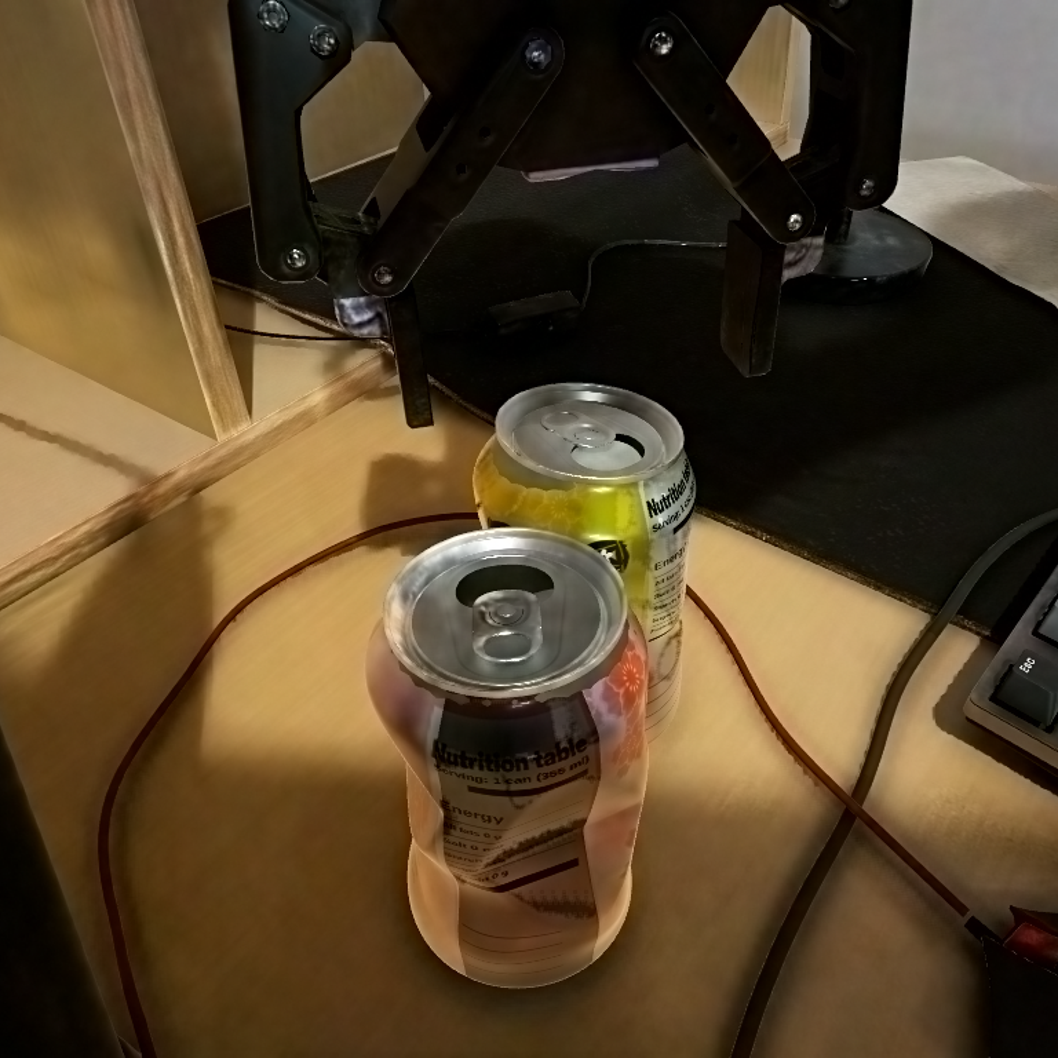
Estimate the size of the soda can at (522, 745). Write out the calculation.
Real span ≈ 12.2 cm
Opposite edges: (478, 530), (569, 976)
Span in pixels = √((569 - 478)² + (976 - 530)²) = 455 px
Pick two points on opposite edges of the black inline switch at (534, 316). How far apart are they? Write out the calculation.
Real span ≈ 5.8 cm
Opposite edges: (483, 329), (581, 306)
Span in pixels = √((581 - 483)² + (329 - 306)²) = 101 px
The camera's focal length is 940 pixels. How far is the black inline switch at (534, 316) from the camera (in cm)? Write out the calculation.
Depth = focal length · real span / span in pixels = 940 · 5.8 / 101 = 54.0 cm
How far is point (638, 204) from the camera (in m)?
0.664
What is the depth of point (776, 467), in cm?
44.7
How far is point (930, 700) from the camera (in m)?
0.340
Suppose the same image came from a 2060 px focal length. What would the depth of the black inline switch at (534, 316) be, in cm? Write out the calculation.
Depth = focal length · real span / span in pixels = 2060 · 5.8 / 101 = 118.3 cm
